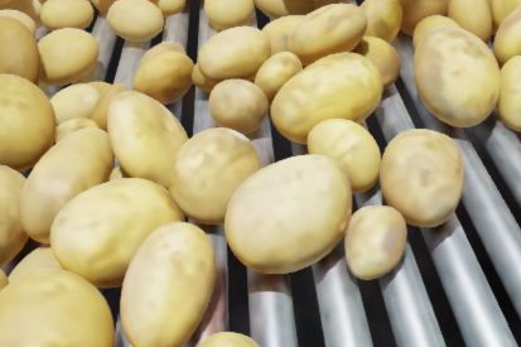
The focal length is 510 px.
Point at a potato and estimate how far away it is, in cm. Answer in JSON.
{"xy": [366, 234], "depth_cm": 24.2}
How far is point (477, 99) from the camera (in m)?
0.302
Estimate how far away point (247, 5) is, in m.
0.430
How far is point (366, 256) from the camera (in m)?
0.238
